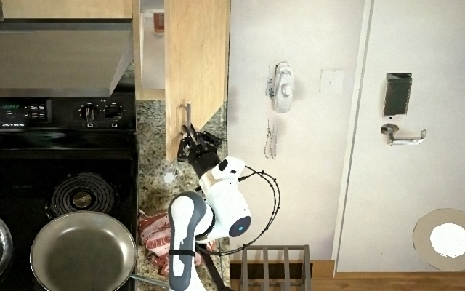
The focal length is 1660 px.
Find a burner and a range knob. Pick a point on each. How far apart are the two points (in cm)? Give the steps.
Burner: pixel (83, 198), depth: about 512.0 cm
Range knob: pixel (91, 111), depth: about 503.5 cm
Offset across the image: about 26.8 cm
Depth offset = 512.0 - 503.5 = 8.5 cm
Total distance = sqrt(offset across the image^2 + depth offset^2) = sqrt(26.8^2 + 8.5^2) = 28.1 cm
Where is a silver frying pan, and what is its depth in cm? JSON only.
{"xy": [107, 257], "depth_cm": 499.1}
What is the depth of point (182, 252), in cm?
422.5
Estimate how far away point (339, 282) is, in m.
6.052
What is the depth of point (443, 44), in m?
4.990
